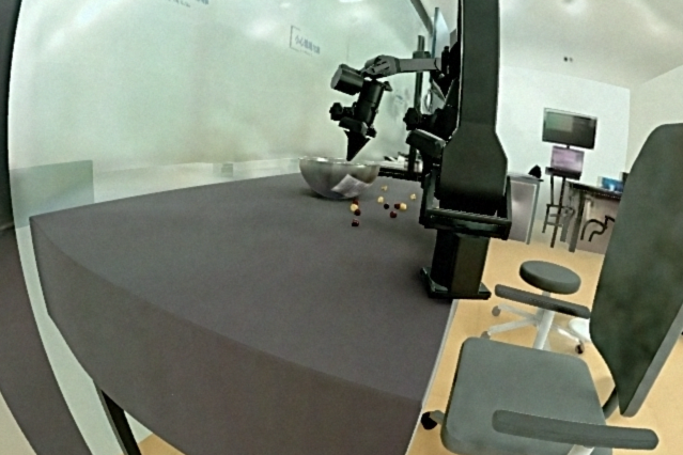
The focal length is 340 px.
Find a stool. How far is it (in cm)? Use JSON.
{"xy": [534, 275], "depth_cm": 135.9}
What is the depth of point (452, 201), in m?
0.315
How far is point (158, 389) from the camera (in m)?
0.298
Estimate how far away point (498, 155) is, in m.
0.289
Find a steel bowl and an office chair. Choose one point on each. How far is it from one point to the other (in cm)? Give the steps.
Steel bowl: pixel (343, 175), depth ≈ 74.7 cm
Office chair: pixel (505, 399), depth ≈ 62.1 cm
Offset across the image ≈ 63.3 cm
Depth offset = 74.7 - 62.1 = 12.6 cm
Straight-line distance = √(offset across the image² + depth offset²) = √(63.3² + 12.6²) = 64.5 cm
